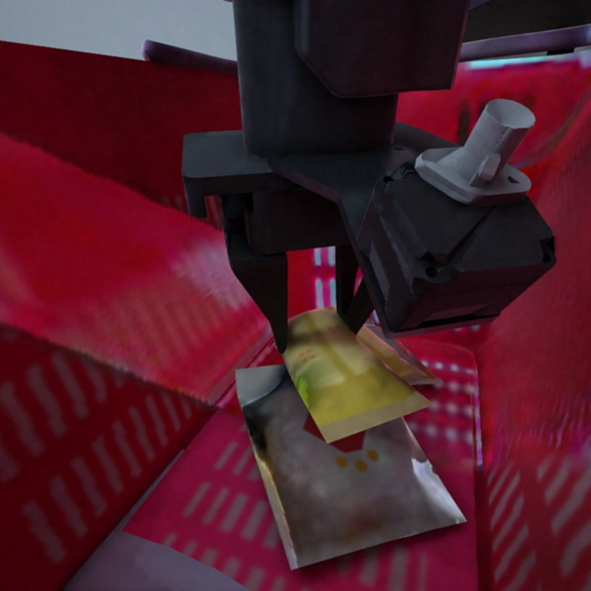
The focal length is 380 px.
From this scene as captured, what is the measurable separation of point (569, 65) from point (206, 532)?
0.34 meters

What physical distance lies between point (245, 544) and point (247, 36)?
0.671 ft

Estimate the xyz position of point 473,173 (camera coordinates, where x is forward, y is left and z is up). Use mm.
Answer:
(63, -30, 20)

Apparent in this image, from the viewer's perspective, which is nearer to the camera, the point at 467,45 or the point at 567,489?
the point at 567,489

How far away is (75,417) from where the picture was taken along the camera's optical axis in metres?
0.17

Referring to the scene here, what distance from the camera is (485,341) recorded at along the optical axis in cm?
28.7

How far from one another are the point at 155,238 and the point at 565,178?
0.23m

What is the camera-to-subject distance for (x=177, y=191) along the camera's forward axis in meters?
0.23

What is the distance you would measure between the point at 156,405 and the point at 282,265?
13.2cm

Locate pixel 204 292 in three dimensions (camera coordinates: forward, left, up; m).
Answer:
(0.256, 0.062, 0.002)

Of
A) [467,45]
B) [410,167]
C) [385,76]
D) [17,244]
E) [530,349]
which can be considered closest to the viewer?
[410,167]

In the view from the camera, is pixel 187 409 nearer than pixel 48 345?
No

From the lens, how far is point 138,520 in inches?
7.53

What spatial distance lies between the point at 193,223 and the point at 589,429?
0.22m

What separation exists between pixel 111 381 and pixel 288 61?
0.534ft

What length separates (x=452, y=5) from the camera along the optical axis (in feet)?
0.35

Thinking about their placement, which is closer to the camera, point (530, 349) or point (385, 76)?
point (385, 76)

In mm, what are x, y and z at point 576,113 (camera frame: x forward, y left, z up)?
(221, -164, 106)

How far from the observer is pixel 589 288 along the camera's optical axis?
0.14 meters

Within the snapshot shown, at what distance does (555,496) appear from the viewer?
0.405 ft

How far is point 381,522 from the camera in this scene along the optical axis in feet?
0.55

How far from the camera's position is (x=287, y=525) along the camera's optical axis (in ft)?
0.54

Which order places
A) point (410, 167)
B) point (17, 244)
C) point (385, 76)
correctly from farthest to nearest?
1. point (17, 244)
2. point (385, 76)
3. point (410, 167)
